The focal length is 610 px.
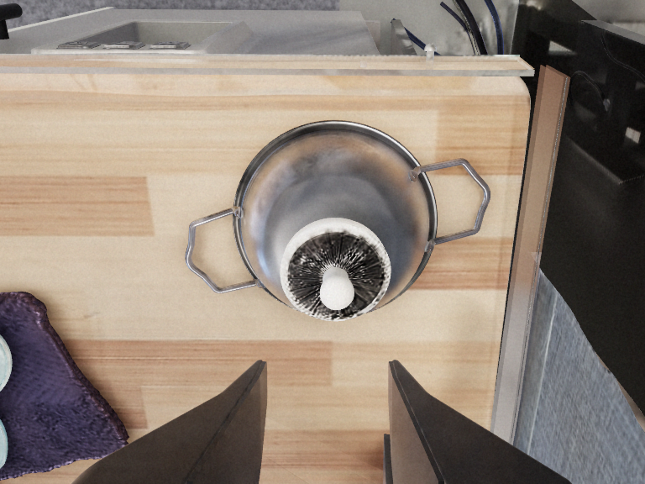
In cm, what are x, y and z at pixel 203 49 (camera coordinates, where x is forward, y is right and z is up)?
(38.3, -7.4, 12.0)

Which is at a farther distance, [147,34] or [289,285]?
[147,34]

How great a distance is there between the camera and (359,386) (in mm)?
336

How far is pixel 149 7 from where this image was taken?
823 mm

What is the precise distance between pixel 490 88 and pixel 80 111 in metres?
0.181

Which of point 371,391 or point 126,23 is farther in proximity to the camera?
point 126,23

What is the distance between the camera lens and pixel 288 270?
247 mm

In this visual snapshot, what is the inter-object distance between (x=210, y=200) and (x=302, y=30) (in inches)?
13.52

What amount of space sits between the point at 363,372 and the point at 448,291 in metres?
0.066

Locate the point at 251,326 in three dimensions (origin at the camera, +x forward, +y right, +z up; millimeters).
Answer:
(321, -37, -44)

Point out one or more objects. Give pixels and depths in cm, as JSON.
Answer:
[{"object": "white mushroom", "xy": [357, 275], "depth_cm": 24.7}, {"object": "silver metal pan", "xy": [291, 197], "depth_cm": 26.0}]

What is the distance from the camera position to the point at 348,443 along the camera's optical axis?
13.90 inches

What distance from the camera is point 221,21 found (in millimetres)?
540

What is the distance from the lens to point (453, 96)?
26.7cm

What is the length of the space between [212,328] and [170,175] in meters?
0.085

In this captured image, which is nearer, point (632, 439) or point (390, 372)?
point (390, 372)

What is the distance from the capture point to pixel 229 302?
1.034ft

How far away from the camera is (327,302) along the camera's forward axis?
231 mm
